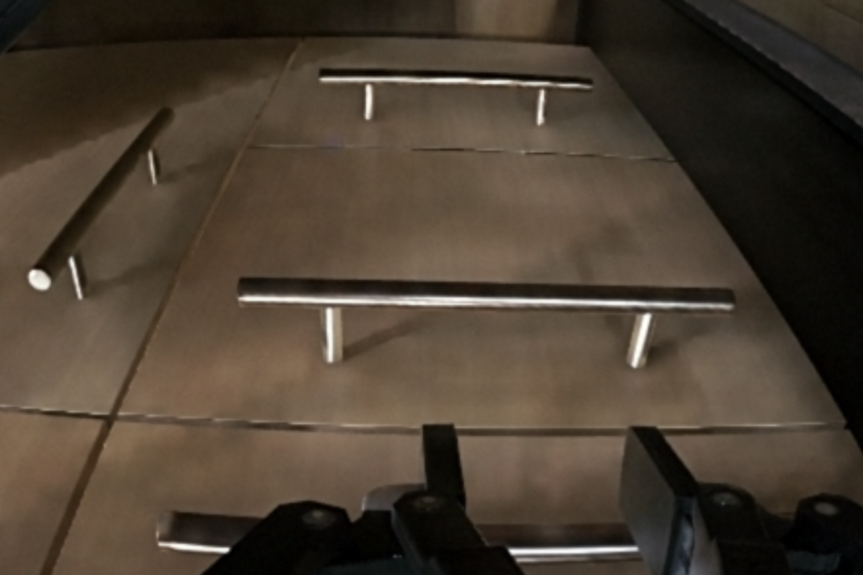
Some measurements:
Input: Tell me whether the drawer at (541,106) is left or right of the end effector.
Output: Right.
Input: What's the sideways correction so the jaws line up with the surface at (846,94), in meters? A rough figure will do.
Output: Right: 0.17 m.
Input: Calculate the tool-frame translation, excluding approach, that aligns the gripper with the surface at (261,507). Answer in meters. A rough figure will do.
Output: Left: 0.08 m, down: 0.05 m.
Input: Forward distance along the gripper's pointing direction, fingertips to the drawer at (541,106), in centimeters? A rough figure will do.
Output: 41 cm.
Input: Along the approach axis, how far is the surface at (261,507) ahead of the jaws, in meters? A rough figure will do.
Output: 0.07 m.
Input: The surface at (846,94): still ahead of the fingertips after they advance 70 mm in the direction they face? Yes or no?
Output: Yes.
